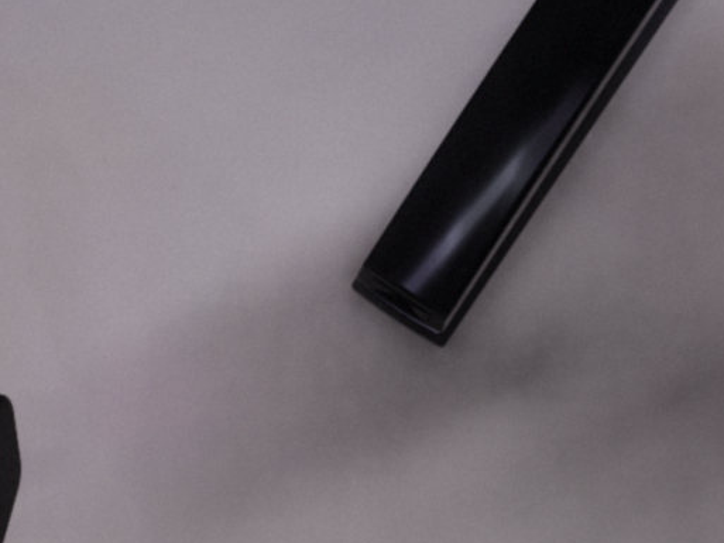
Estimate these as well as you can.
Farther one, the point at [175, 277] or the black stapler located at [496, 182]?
The point at [175, 277]
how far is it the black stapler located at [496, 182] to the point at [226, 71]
11.9 centimeters
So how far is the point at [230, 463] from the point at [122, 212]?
9.9 centimeters
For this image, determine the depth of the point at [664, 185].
29.7 centimeters
